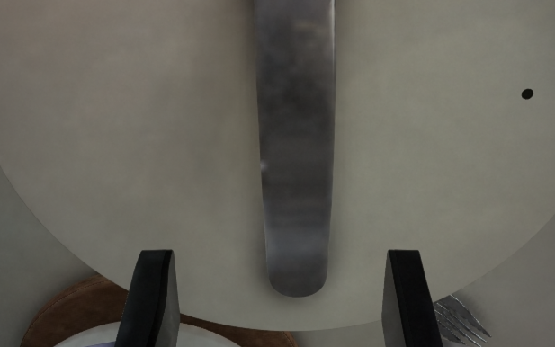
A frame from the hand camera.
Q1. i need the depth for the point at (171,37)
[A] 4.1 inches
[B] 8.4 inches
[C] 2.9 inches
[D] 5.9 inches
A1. B

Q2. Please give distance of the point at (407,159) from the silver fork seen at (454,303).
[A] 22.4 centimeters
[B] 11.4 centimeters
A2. A

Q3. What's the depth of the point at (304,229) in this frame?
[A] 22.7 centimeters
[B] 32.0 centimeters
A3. A

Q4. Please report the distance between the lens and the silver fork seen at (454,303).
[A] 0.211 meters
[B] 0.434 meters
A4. B

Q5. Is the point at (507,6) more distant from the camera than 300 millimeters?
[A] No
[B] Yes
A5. A

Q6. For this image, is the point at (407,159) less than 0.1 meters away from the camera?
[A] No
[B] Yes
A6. A

